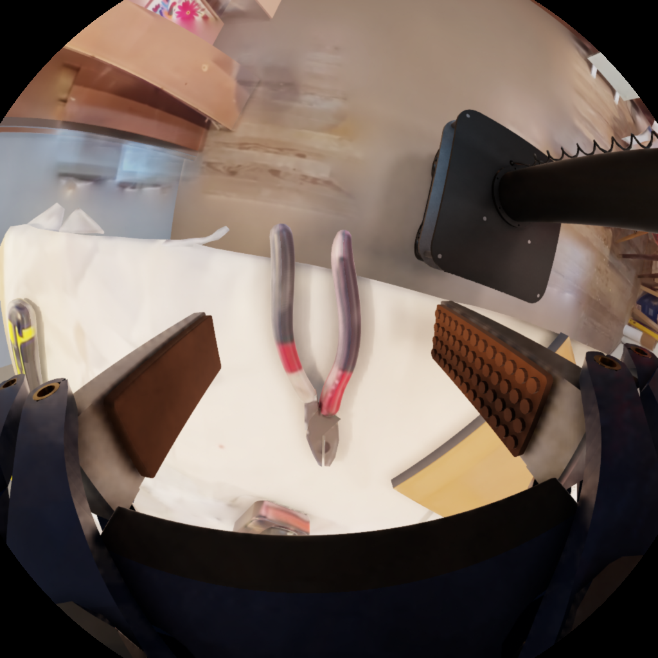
Operator: If we only count the gripper's forward direction, how far is the surface at (320,457) from the fingertips?
Options: 0.018 meters | 0.057 meters | 0.032 meters
Robot: 0.057 meters
Operator: If we only count the gripper's forward direction, how far is the utility knife from the fingertips?
Options: 0.049 meters | 0.100 meters
Robot: 0.049 meters
Operator: If we only count the gripper's forward direction, how far is the surface at (285,524) from the fingertips?
Options: 0.028 meters | 0.122 meters | 0.074 meters | 0.046 meters
Robot: 0.046 meters
Operator: If we only count the gripper's forward direction, how far is the surface at (426,475) from the fingertips?
Options: 0.027 meters | 0.112 meters | 0.227 meters | 0.055 meters
Robot: 0.055 meters
Operator: Homework: in the wrist camera image, how far above or below the gripper axis is the utility knife?
Options: up: 0.046 meters | down: 0.046 meters
Robot: down: 0.046 meters
Operator: is the utility knife more right than the gripper fingers
Options: No | Yes
Robot: No
Operator: For alignment with the surface at (285,524), would you move the gripper left or right?
Options: left | right
Robot: left
Operator: In the tool frame, what's the up-or-down component of the offset to the surface at (426,475) from the tool axis?
Options: up: 0.166 meters | down: 0.166 meters
Robot: down: 0.166 meters
